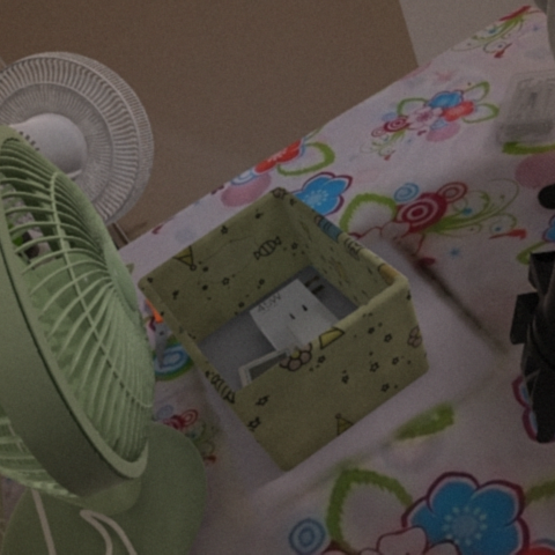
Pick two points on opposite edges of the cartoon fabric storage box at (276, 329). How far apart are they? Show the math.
Physical size ~ 15.8 cm
Endpoints: (208, 381), (376, 255)
Size in pixels = sqrt((376 - 208)**2 + (381 - 255)**2) = 210 px
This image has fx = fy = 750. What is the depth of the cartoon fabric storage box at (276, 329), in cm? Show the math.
Distance = focal length * physical size / size in pixels = 750 * 15.8 / 210 = 56.4 cm
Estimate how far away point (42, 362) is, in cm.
34.9
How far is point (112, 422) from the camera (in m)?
0.419
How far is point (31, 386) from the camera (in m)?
0.351
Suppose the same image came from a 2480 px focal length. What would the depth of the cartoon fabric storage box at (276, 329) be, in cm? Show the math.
Distance = focal length * physical size / size in pixels = 2480 * 15.8 / 210 = 186.6 cm
